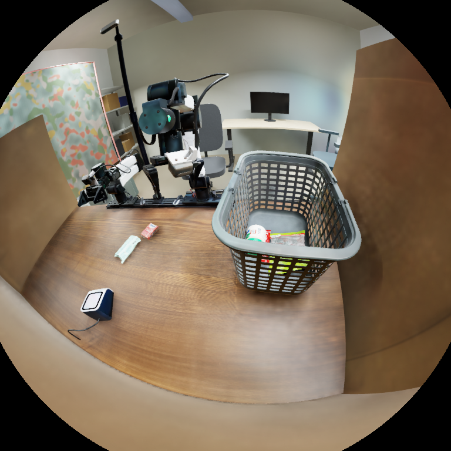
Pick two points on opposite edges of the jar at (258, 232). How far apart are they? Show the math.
True size ≈ 6.3 cm
Endpoints: (247, 231), (265, 234)
Apparent size = √((265 - 247)² + (234 - 231)²) = 18 px
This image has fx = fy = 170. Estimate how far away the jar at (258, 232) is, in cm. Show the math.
Distance from the camera = focal length · true size / apparent size = 170 · 6.3 / 18 = 59.5 cm
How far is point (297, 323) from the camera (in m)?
0.411
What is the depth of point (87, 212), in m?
0.928
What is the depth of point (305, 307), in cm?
44.2
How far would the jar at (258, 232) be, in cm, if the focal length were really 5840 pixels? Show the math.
Distance from the camera = focal length · true size / apparent size = 5840 · 6.3 / 18 = 2044.0 cm
